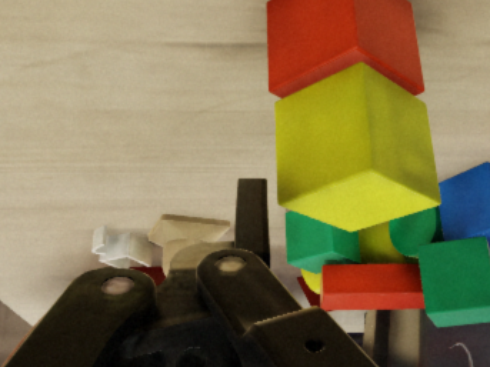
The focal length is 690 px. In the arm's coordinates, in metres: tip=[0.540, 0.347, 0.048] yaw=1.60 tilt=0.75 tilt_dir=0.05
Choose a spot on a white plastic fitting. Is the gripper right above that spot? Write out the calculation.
White plastic fitting: at (109, 244)
Where the gripper would land: (370, 105)
Error right in the image ≈ -0.106 m
Error up in the image ≈ -0.191 m
Image right, in the arm's axes = (cos(yaw), sin(yaw)) = (cos(1.60), sin(1.60)) = (-0.029, 1.000)
Image up, in the arm's axes = (-sin(yaw), cos(yaw)) = (-1.000, -0.029)
Move = error right × image right + error up × image up = -0.106 × (-0.029, 1.000) + (-0.191) × (-1.000, -0.029) = (0.194, -0.100) m
Goal = tip + move = (0.540, 0.347) + (0.194, -0.100) = (0.734, 0.247) m
Length of the move = √(0.194² + (-0.100)²) = 0.218 m
Lined up (within 0.02 m)? 0.218 ≥ 0.02, so no
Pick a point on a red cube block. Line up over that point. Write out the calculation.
Red cube block: at (312, 32)
Where the gripper would land: (370, 105)
Error right in the image ≈ -0.016 m
Error up in the image ≈ 0.017 m
Image right, in the arm's axes = (cos(yaw), sin(yaw)) = (cos(1.60), sin(1.60)) = (-0.029, 1.000)
Image up, in the arm's axes = (-sin(yaw), cos(yaw)) = (-1.000, -0.029)
Move = error right × image right + error up × image up = -0.016 × (-0.029, 1.000) + 0.017 × (-1.000, -0.029) = (-0.017, -0.016) m
Goal = tip + move = (0.540, 0.347) + (-0.017, -0.016) = (0.523, 0.331) m
Length of the move = √((-0.017)² + (-0.016)²) = 0.023 m
Lined up to begin with (within 0.02 m)? 0.023 ≥ 0.02, so no
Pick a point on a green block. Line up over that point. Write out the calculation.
Green block: at (473, 292)
Where the gripper would land: (370, 105)
Error right in the image ≈ 0.058 m
Error up in the image ≈ -0.115 m
Image right, in the arm's axes = (cos(yaw), sin(yaw)) = (cos(1.60), sin(1.60)) = (-0.029, 1.000)
Image up, in the arm's axes = (-sin(yaw), cos(yaw)) = (-1.000, -0.029)
Move = error right × image right + error up × image up = 0.058 × (-0.029, 1.000) + (-0.115) × (-1.000, -0.029) = (0.113, 0.061) m
Goal = tip + move = (0.540, 0.347) + (0.113, 0.061) = (0.653, 0.408) m
Length of the move = √(0.113² + 0.061²) = 0.128 m
Lined up to begin with (within 0.02 m)? 0.128 ≥ 0.02, so no
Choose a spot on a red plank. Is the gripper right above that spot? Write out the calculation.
Red plank: at (380, 290)
Where the gripper would land: (370, 105)
Error right in the image ≈ 0.027 m
Error up in the image ≈ -0.151 m
Image right, in the arm's axes = (cos(yaw), sin(yaw)) = (cos(1.60), sin(1.60)) = (-0.029, 1.000)
Image up, in the arm's axes = (-sin(yaw), cos(yaw)) = (-1.000, -0.029)
Move = error right × image right + error up × image up = 0.027 × (-0.029, 1.000) + (-0.151) × (-1.000, -0.029) = (0.150, 0.031) m
Goal = tip + move = (0.540, 0.347) + (0.150, 0.031) = (0.690, 0.378) m
Length of the move = √(0.150² + 0.031²) = 0.153 m
Lined up (within 0.02 m)? 0.153 ≥ 0.02, so no
